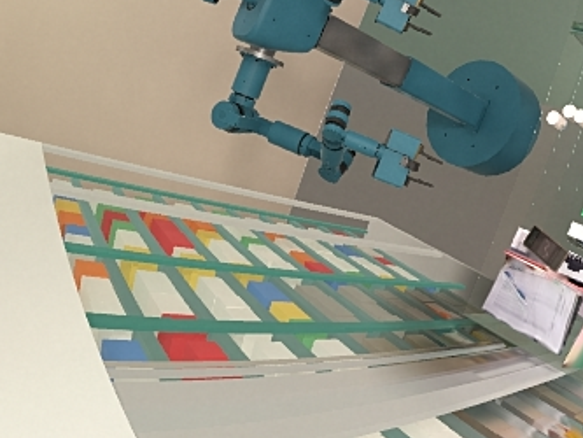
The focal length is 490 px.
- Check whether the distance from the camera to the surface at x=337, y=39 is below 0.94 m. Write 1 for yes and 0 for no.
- 0
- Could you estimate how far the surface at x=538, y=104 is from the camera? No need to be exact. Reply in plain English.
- Maybe 2.2 m.
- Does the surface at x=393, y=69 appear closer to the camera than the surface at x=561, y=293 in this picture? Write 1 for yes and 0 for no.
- 0
